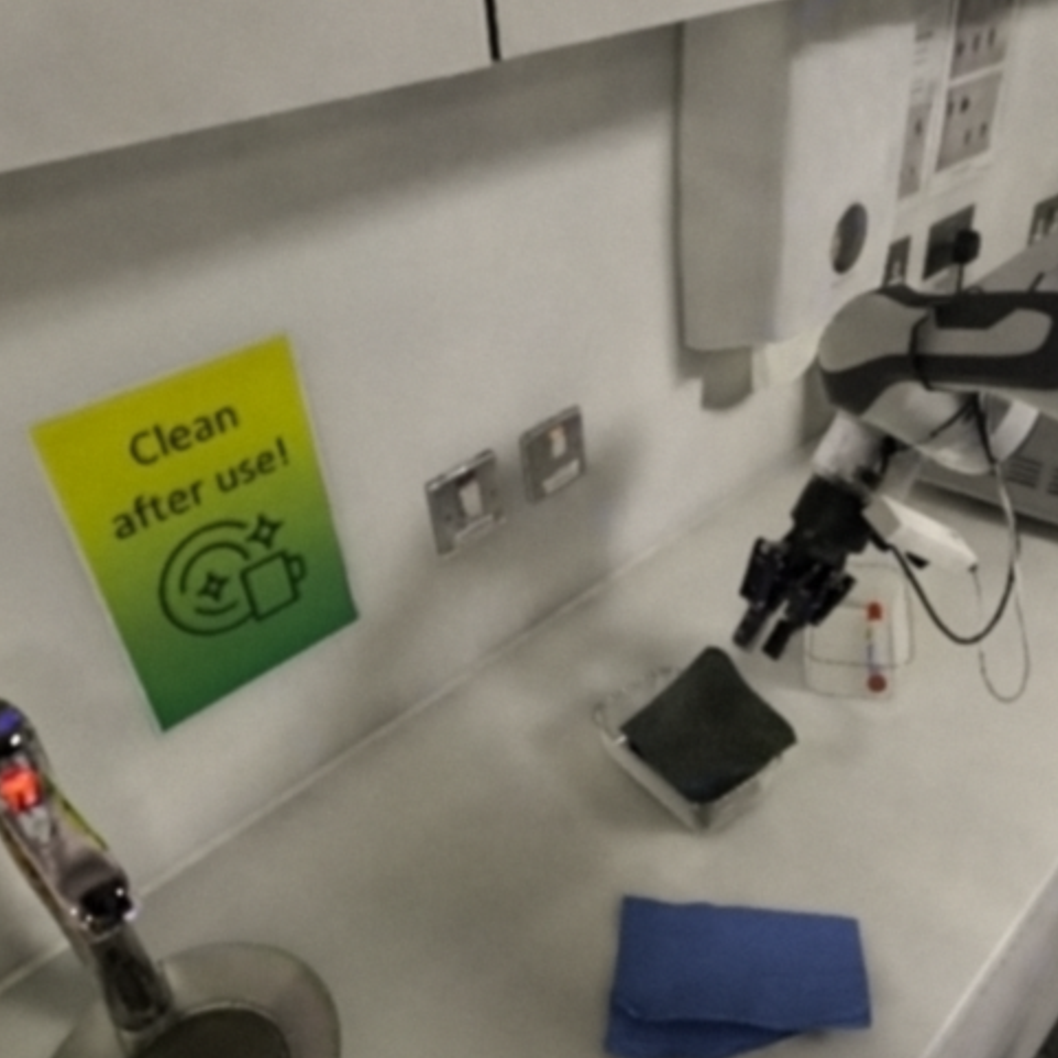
the blue towel at pixel (801, 964) - width: 123 millimetres
the blue towel at pixel (801, 964) estimated length: 193 millimetres
the blue towel at pixel (801, 964) camera distance: 769 millimetres
